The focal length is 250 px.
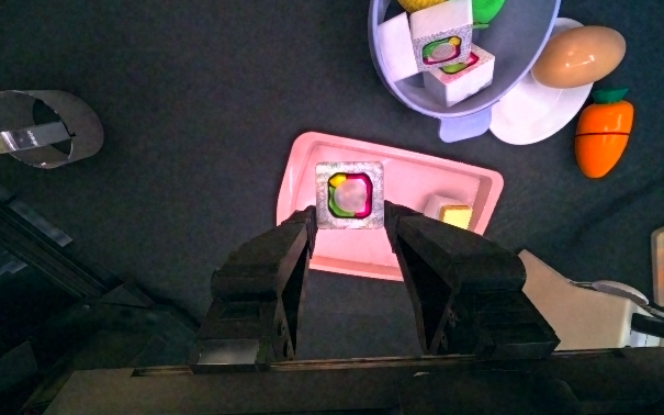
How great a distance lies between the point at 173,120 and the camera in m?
0.225

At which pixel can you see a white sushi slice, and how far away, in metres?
(350, 205), 0.140 metres

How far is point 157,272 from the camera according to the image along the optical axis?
29.3cm

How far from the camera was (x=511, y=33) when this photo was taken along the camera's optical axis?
18.9cm

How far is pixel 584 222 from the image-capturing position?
301 mm

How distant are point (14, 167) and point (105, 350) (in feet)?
0.647

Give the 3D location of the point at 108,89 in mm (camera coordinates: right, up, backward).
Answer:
(-185, 97, -212)

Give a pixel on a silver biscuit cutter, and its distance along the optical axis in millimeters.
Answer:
[26, 141], 169 millimeters

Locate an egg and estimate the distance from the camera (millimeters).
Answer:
[558,63], 190 millimeters

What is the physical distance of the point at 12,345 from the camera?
32.2cm

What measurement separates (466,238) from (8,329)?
521mm

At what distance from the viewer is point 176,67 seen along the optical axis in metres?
0.208

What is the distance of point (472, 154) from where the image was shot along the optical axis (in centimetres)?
25.6

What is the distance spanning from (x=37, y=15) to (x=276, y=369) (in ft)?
0.979

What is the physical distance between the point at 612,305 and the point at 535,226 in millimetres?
102

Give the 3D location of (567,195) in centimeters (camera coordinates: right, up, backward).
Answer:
(26.5, 1.3, -28.4)

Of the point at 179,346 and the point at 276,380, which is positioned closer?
the point at 276,380

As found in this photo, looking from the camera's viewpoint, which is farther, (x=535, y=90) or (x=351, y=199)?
(x=535, y=90)

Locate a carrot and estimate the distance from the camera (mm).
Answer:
(595, 161), 237 mm

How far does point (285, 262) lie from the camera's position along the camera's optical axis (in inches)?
3.27

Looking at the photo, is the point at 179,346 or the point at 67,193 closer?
the point at 67,193
